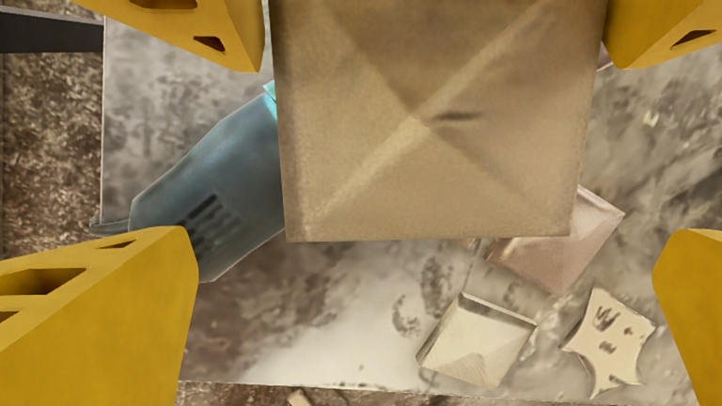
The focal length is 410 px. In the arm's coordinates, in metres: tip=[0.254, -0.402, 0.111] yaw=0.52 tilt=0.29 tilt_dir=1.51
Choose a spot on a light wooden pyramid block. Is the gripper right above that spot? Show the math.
Light wooden pyramid block: pixel (489, 345)
Spot straight below the gripper: (402, 221)
Offset right in the image ≈ 0.108 m
Offset up in the image ≈ -0.164 m
Image right, in the arm's axes = (cos(yaw), sin(yaw)) = (cos(0.52), sin(0.52)) = (0.868, 0.497)
Image up, in the arm's axes = (-sin(yaw), cos(yaw)) = (-0.497, 0.868)
Move = offset right · image right + offset up · image up = 0.108 · (0.868, 0.497) + (-0.164) · (-0.497, 0.868) = (0.175, -0.089) m
Target = tip + move = (0.254, -0.402) + (0.175, -0.089) = (0.429, -0.491) m
Distance to move = √(0.175² + (-0.089)²) = 0.196 m
Lined up (within 0.02 m)? 0.196 ≥ 0.02, so no
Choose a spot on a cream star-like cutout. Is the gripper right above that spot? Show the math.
Cream star-like cutout: pixel (612, 363)
Spot straight below the gripper: (402, 221)
Offset right in the image ≈ 0.224 m
Offset up in the image ≈ -0.203 m
Image right, in the arm's axes = (cos(yaw), sin(yaw)) = (cos(0.52), sin(0.52)) = (0.868, 0.497)
Image up, in the arm's axes = (-sin(yaw), cos(yaw)) = (-0.497, 0.868)
Move = offset right · image right + offset up · image up = 0.224 · (0.868, 0.497) + (-0.203) · (-0.497, 0.868) = (0.295, -0.065) m
Target = tip + move = (0.254, -0.402) + (0.295, -0.065) = (0.549, -0.467) m
Distance to move = √(0.295² + (-0.065)²) = 0.302 m
Lined up (within 0.02 m)? 0.302 ≥ 0.02, so no
